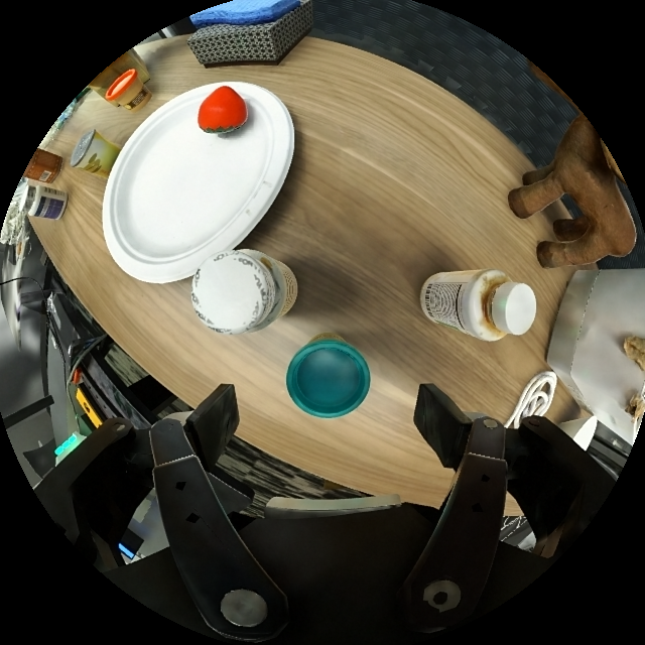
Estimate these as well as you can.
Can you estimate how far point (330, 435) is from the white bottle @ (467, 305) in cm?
Around 16.5 centimeters.
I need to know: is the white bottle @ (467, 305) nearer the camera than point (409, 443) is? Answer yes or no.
Yes.
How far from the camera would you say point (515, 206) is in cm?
Around 15.2 centimeters.
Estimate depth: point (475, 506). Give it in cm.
Around 2.6 centimeters.
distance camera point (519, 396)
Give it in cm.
Around 19.5 centimeters.
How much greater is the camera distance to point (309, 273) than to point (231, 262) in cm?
Around 8.3 centimeters.
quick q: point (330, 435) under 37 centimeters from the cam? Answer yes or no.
Yes.
